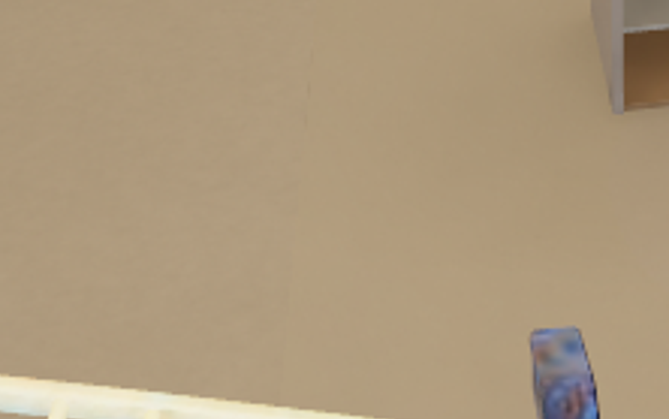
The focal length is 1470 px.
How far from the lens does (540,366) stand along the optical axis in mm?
416

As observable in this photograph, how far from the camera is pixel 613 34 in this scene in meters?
1.905

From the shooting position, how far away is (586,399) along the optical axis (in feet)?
1.329

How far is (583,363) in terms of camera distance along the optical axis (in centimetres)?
41.5

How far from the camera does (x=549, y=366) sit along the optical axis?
16.34 inches

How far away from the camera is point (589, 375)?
16.10 inches

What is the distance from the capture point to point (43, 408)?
394mm

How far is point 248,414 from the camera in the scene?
1.296 ft
